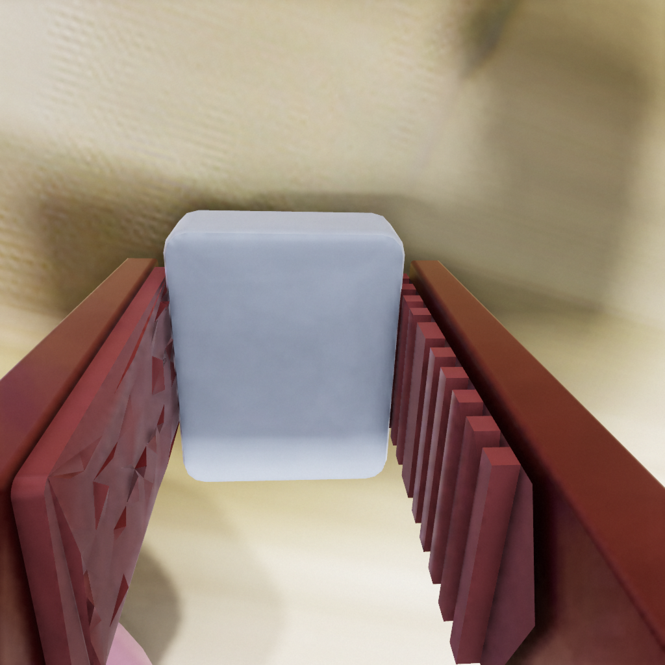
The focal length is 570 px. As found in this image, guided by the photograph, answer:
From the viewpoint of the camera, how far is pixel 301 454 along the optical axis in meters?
0.077

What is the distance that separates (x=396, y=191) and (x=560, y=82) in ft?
0.099

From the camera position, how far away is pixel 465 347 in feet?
0.175

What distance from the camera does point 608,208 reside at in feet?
0.322

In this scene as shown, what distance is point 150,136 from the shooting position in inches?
3.46

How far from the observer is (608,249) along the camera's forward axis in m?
0.101

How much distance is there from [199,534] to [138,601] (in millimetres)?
24

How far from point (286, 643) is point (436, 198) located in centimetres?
11.0

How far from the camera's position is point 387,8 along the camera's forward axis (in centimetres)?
8.3

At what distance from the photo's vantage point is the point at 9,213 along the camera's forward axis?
91 millimetres

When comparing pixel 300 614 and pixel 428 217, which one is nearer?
pixel 428 217

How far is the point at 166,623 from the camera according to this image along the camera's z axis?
132mm

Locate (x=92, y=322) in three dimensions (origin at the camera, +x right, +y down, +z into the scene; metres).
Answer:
(-0.023, -0.001, 0.054)

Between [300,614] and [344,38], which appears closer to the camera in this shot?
[344,38]

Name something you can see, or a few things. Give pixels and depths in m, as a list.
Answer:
- gray eraser (282, 378): 0.072 m

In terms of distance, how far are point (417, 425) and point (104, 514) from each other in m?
0.032

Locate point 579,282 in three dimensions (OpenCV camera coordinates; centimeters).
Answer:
(4.5, -0.9, 10.4)
